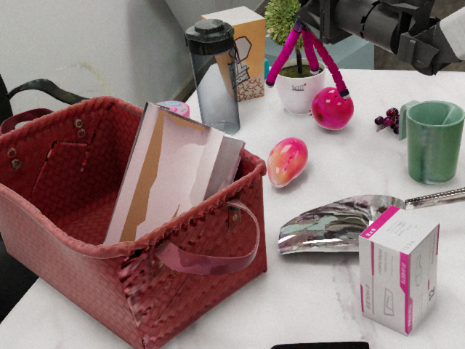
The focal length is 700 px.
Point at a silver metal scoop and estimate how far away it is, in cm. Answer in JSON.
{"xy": [340, 230], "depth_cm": 101.9}
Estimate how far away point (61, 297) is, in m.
0.965
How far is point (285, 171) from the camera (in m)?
1.112
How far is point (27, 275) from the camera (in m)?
1.485
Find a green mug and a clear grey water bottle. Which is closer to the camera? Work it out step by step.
Green mug: at (428, 137), depth ≈ 106.1 cm
Clear grey water bottle: at (205, 70), depth ≈ 123.8 cm
Compare the depths: 106.1 < 123.8
Closer to the camera: green mug
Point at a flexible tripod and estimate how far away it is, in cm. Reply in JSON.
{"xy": [271, 77], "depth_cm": 114.6}
